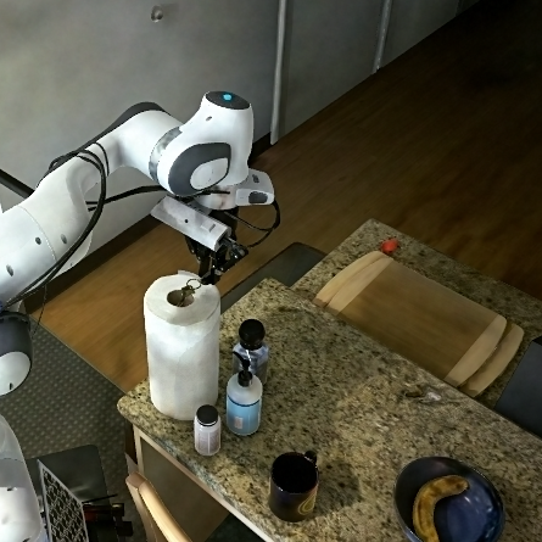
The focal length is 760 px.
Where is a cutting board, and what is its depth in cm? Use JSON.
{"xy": [481, 381], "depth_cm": 166.8}
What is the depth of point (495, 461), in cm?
141.6
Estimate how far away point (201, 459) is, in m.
1.443
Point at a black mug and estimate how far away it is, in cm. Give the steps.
Location: (292, 487)
Edge pixels: (293, 451), (293, 522)
Span in the image = 522 - 451 = 71 px
True span: about 12.3 cm
Depth = focal length * true span / span in the image = 760 * 12.3 / 71 = 131.7 cm
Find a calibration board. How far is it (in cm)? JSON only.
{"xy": [59, 513], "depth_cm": 143.9}
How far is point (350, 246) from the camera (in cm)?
203.2
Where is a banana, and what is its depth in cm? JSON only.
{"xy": [426, 520], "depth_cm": 128.6}
